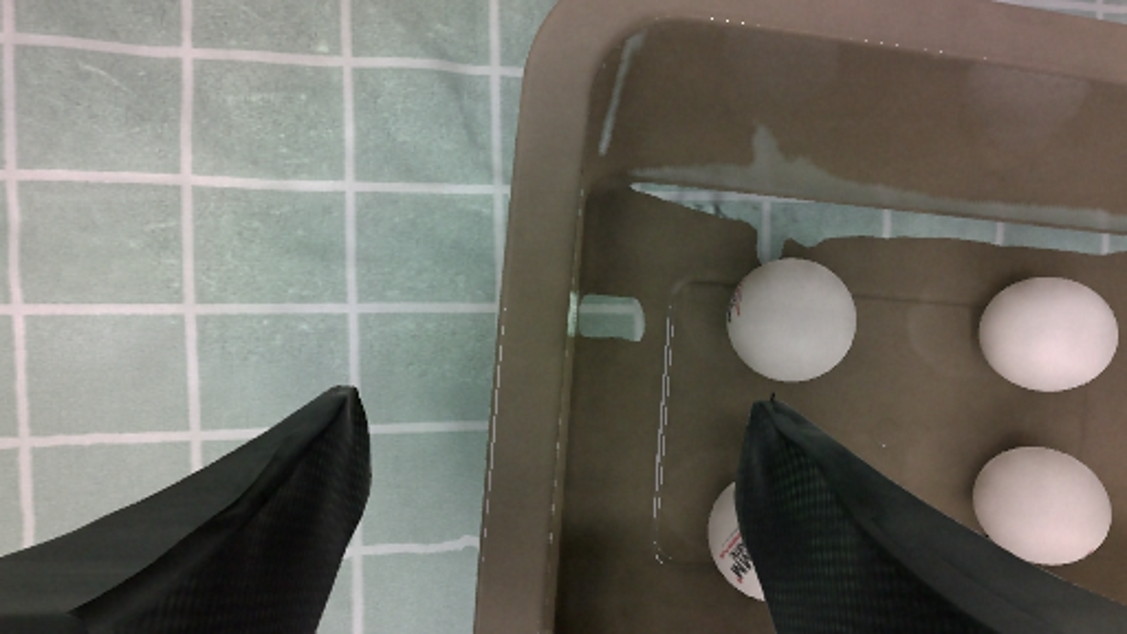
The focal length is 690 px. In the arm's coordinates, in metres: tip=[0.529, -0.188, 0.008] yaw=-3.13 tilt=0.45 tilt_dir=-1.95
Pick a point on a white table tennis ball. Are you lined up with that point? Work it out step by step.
White table tennis ball: at (1044, 485)
Where the gripper would land: (542, 411)
Offset right in the image ~ 0.179 m
Offset up in the image ~ -0.031 m
Image right, in the arm's axes = (cos(yaw), sin(yaw)) = (cos(-3.13), sin(-3.13)) = (-1.000, -0.012)
Image up, in the arm's axes = (-sin(yaw), cos(yaw)) = (0.012, -1.000)
Move = offset right * image right + offset up * image up = 0.179 * (-1.000, -0.012) + (-0.031) * (0.012, -1.000) = (-0.179, 0.029) m
Target = tip + move = (0.529, -0.188) + (-0.179, 0.029) = (0.350, -0.159) m
Distance to move = sqrt((-0.179)**2 + 0.029**2) = 0.181 m
Lined up (within 0.02 m)? 0.181 >= 0.02, so no
